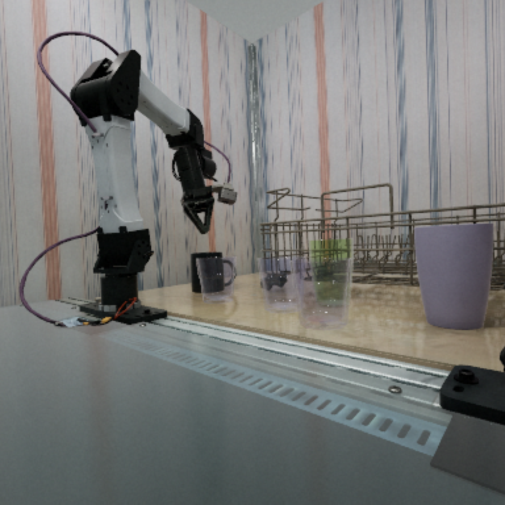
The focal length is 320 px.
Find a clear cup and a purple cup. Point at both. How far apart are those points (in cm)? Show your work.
Clear cup: pixel (316, 305), depth ~ 41.3 cm
Purple cup: pixel (466, 280), depth ~ 37.8 cm
Difference across the image ~ 17.2 cm
Depth difference = 41.3 - 37.8 = 3.5 cm
Total distance = sqrt(difference across the image**2 + depth difference**2) = sqrt(17.2**2 + 3.5**2) = 17.6 cm
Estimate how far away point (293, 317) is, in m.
0.493
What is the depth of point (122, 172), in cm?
56.2
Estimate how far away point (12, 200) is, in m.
0.730
